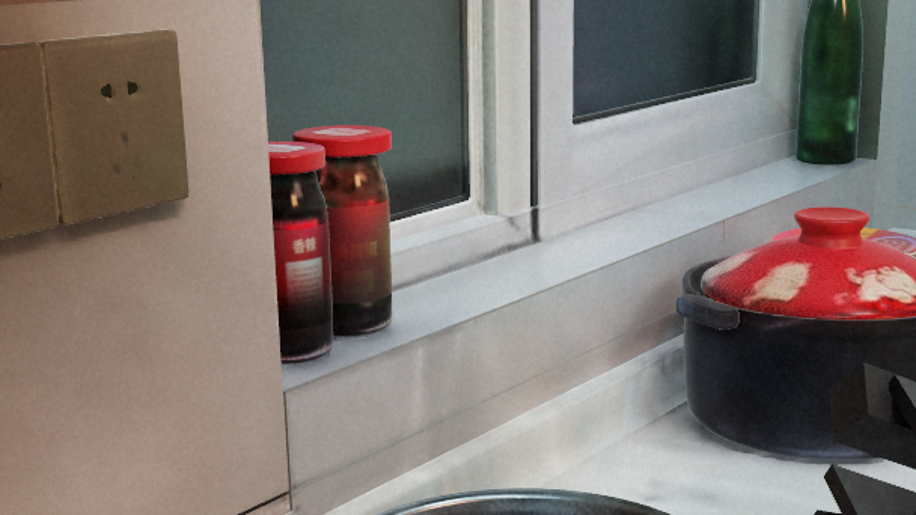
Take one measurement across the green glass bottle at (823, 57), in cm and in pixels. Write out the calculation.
Real size ≈ 6.7 cm
Endpoints: (801, 56), (863, 60)
Size in the image = √((863 - 801)² + (60 - 56)²) = 62 px
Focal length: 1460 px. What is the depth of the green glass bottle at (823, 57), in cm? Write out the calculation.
Depth = focal length × real size / size in the image = 1460 × 6.7 / 62 = 157.8 cm
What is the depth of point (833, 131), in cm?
162.9
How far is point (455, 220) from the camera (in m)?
1.209
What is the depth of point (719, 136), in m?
1.540
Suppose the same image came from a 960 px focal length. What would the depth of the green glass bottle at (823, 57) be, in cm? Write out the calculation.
Depth = focal length × real size / size in the image = 960 × 6.7 / 62 = 103.7 cm
